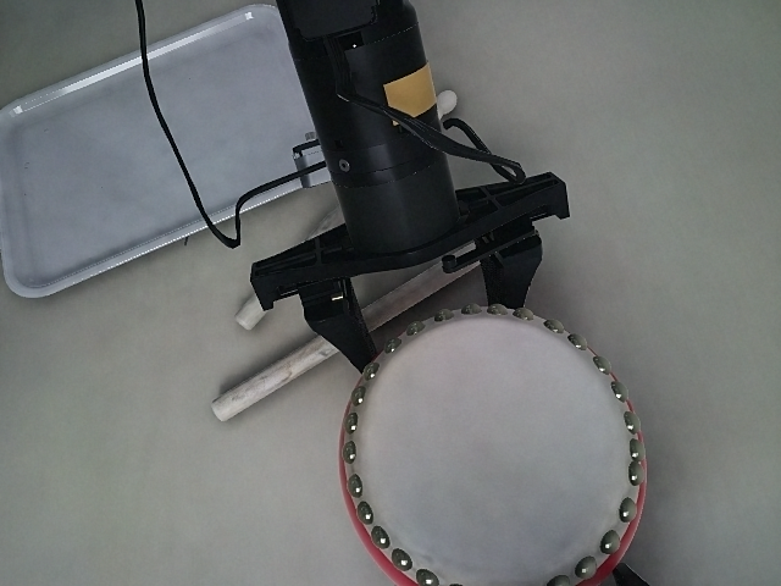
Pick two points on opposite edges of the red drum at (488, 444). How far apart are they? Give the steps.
Real size ~ 12.2 cm
Opposite edges: (339, 444), (644, 444)
Size in pixels = 644 - 339 = 305 px
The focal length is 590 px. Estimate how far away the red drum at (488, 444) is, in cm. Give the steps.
Depth = focal length * real size / size in pixels = 590 * 12.2 / 305 = 23.6 cm
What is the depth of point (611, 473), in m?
0.226
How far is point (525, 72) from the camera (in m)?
0.447
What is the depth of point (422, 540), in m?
0.225
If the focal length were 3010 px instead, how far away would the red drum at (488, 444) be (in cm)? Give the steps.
Depth = focal length * real size / size in pixels = 3010 * 12.2 / 305 = 120.4 cm
